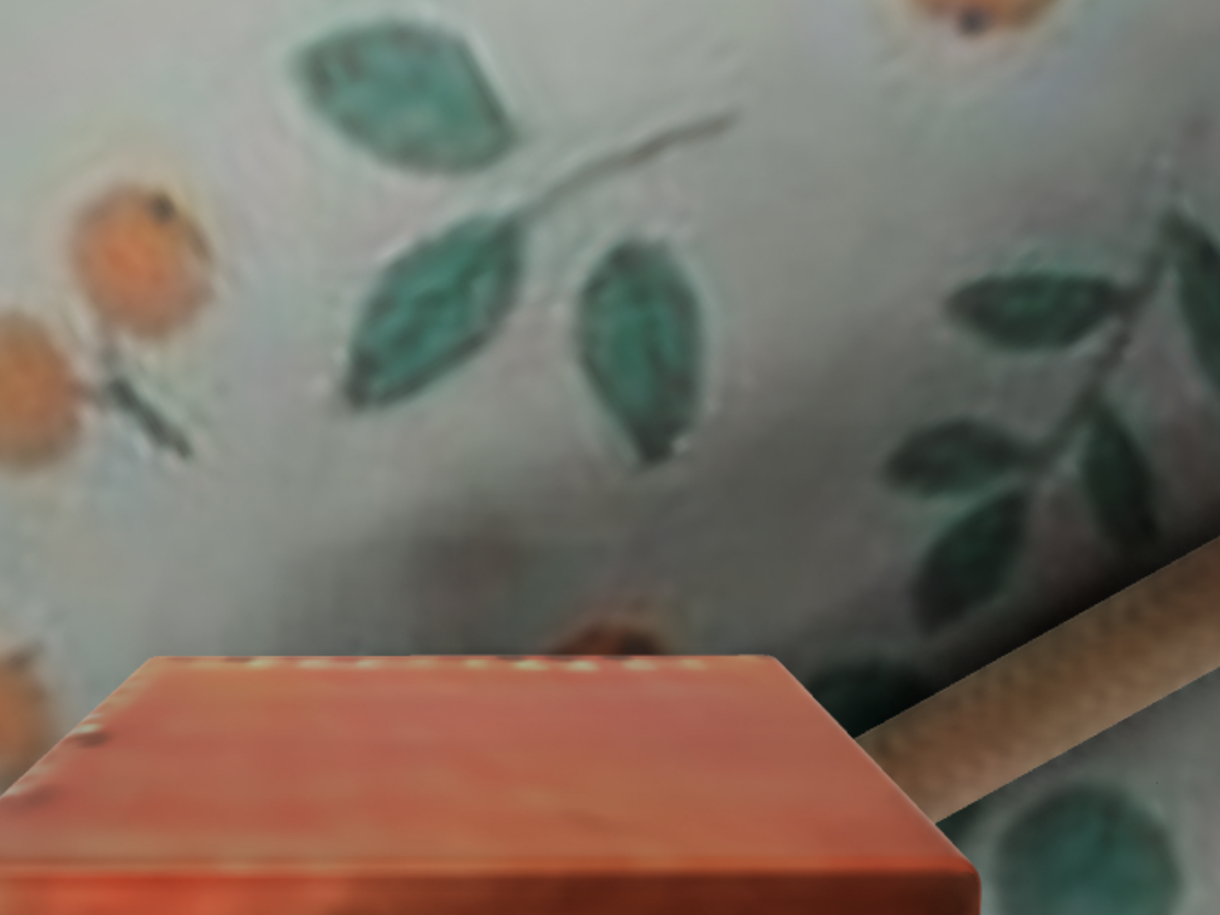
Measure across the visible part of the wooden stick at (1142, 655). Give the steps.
Actual span ≈ 1.6 cm
Endpoints: (1110, 597), (1164, 695)
Apparent span = √((1164 − 1110)² + (695 − 597)²) = 112 px
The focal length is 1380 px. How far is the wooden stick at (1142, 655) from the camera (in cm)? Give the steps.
Depth = focal length × actual span ÷ apparent span = 1380 × 1.6 ÷ 112 = 19.7 cm
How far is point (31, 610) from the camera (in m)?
0.218
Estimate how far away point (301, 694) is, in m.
0.140
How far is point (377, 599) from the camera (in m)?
0.218
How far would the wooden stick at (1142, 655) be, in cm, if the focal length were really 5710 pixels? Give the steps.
Depth = focal length × actual span ÷ apparent span = 5710 × 1.6 ÷ 112 = 81.6 cm
